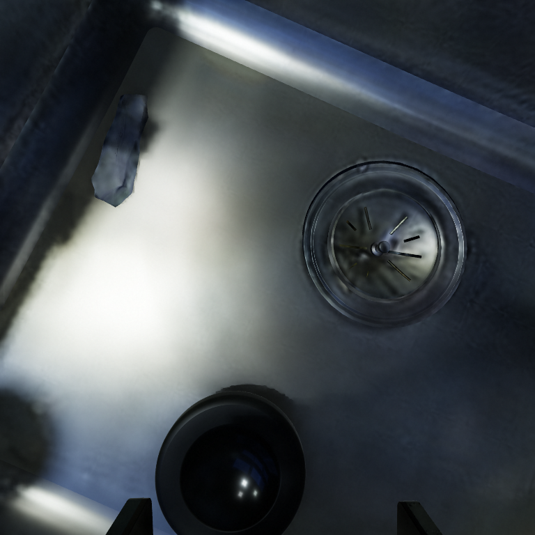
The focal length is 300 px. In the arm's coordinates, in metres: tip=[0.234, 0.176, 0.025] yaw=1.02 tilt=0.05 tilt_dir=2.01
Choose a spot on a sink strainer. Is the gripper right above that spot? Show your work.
Sink strainer: pixel (405, 256)
Spot straight below the gripper: (268, 420)
Gap right in the picture ≈ 0.108 m
Gap up in the picture ≈ 0.106 m
Picture right, in the arm's axes = (cos(yaw), sin(yaw)) = (cos(1.02), sin(1.02)) = (0.523, 0.852)
Picture up, in the arm's axes = (-sin(yaw), cos(yaw)) = (-0.852, 0.523)
Move = gap right × picture right + gap up × picture up = 0.108 × (0.523, 0.852) + 0.106 × (-0.852, 0.523) = (-0.034, 0.147) m
New position = tip + move = (0.234, 0.176) + (-0.034, 0.147) = (0.200, 0.323) m
Length of the move = √((-0.034)² + 0.147²) = 0.151 m
Lined up (within 0.02 m)? 0.151 ≥ 0.02, so no
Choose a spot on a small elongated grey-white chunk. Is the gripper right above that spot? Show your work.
Small elongated grey-white chunk: pixel (113, 179)
Spot straight below the gripper: (268, 420)
Gap right in the picture ≈ -0.108 m
Gap up in the picture ≈ 0.157 m
Picture right, in the arm's axes = (cos(yaw), sin(yaw)) = (cos(1.02), sin(1.02)) = (0.523, 0.852)
Picture up, in the arm's axes = (-sin(yaw), cos(yaw)) = (-0.852, 0.523)
Move = gap right × picture right + gap up × picture up = -0.108 × (0.523, 0.852) + 0.157 × (-0.852, 0.523) = (-0.190, -0.010) m
New position = tip + move = (0.234, 0.176) + (-0.190, -0.010) = (0.044, 0.166) m
Length of the move = √((-0.190)² + (-0.010)²) = 0.190 m
Lined up (within 0.02 m)? 0.190 ≥ 0.02, so no
